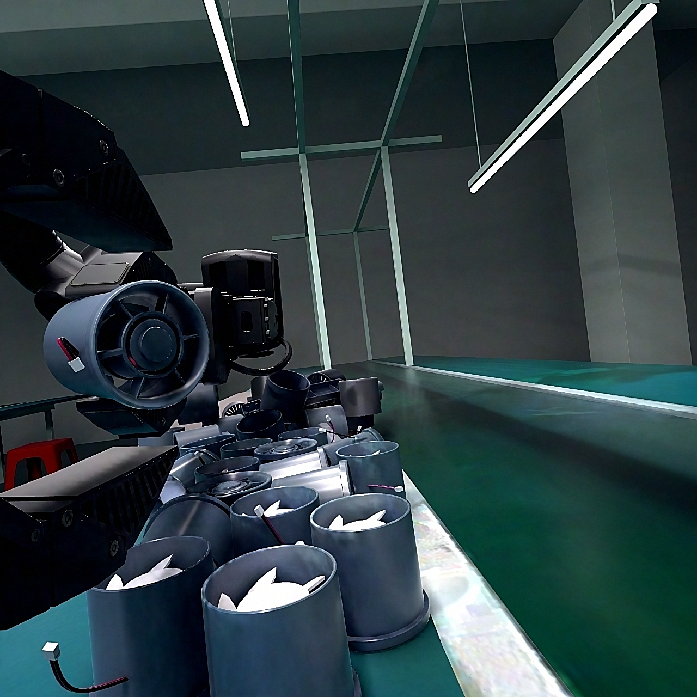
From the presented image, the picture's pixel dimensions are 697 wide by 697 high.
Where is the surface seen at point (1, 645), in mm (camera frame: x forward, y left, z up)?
(256, 193, -165)

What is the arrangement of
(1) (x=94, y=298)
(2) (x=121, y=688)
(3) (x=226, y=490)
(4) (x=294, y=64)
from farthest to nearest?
(4) (x=294, y=64) → (3) (x=226, y=490) → (1) (x=94, y=298) → (2) (x=121, y=688)

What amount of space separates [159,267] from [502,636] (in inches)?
10.97

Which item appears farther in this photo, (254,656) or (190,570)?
(190,570)

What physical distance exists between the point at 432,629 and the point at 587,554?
132mm

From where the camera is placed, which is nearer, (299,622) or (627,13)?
(299,622)

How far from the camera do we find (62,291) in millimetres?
587

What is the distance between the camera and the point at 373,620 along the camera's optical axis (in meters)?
0.215

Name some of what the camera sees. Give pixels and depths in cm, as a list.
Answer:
- gray fan (103, 332): 21.8 cm

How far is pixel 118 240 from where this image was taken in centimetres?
17.3

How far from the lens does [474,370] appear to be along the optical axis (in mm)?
1720

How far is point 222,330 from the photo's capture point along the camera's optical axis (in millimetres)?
394

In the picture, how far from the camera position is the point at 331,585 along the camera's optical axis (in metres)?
0.174

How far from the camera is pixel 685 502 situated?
0.356 m

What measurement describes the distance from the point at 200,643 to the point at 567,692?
0.149 metres

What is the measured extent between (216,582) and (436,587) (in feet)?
0.429

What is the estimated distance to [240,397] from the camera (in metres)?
1.725

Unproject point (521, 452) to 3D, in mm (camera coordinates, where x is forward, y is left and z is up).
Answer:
(553, -208, -125)
